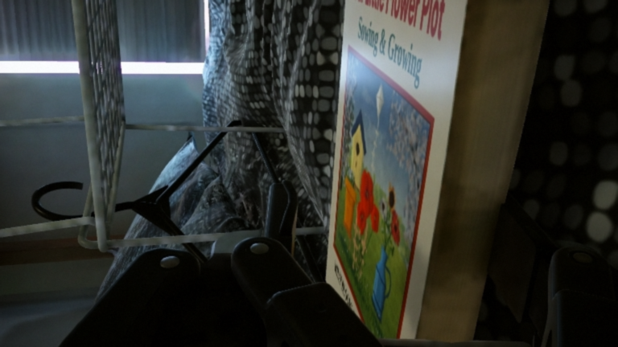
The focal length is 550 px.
(1) In three-dimensional space, how far apart are the white wire shelf rack at (106, 25) and the black clothes hanger at (155, 207) (centimetres)?
Solution: 16.2 cm.
(2) Range to the white wire shelf rack at (106, 25) (centimetres)?
Solution: 47.0 cm.
(3) Can you tell if the black clothes hanger at (155, 207) is more than 90 cm away from the camera?
Solution: Nope.
(4) Find the distance between the spot at (456, 276) and the camera. (Unit: centimetres)
Solution: 16.0 cm.
(5) How far does the camera sit from the spot at (191, 329) (centimetres)?
Solution: 11.4 cm.
(6) What's the depth of the spot at (452, 75) in this frame (centimetres)?
Solution: 13.8 cm.
